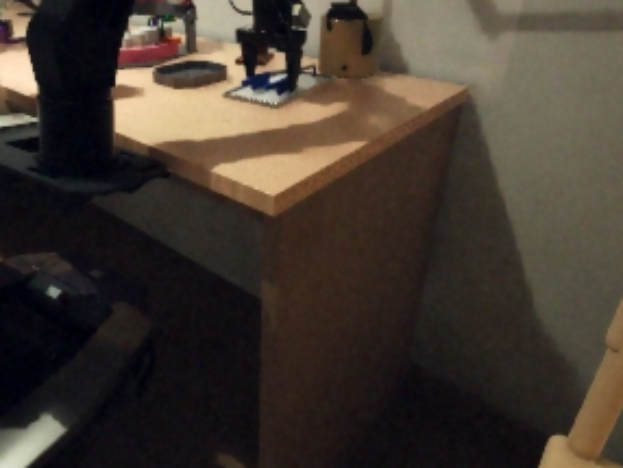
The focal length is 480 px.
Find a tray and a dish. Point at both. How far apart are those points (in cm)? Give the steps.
Tray: at (306, 81), depth: about 85.9 cm
Dish: at (166, 79), depth: about 82.4 cm
Offset across the image: about 24.1 cm
Depth offset = 85.9 - 82.4 = 3.5 cm
Total distance = sqrt(offset across the image^2 + depth offset^2) = sqrt(24.1^2 + 3.5^2) = 24.4 cm
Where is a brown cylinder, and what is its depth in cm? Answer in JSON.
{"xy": [340, 48], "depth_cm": 87.6}
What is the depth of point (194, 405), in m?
1.132
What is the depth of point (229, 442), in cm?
105.0
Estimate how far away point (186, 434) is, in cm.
106.7
